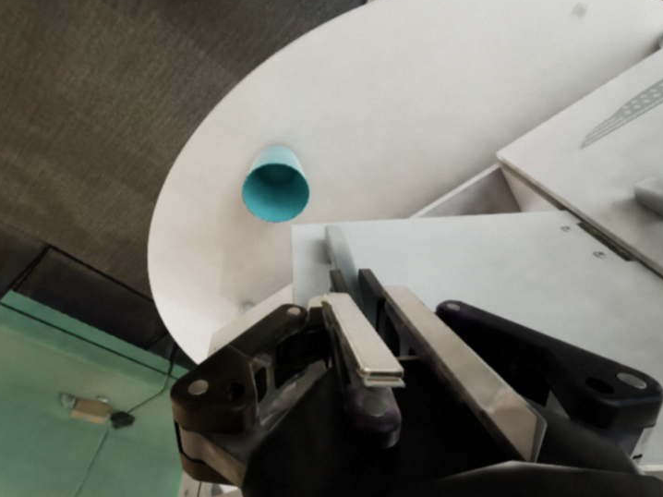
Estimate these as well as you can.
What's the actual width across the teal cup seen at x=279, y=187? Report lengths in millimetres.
It's about 77 millimeters across.
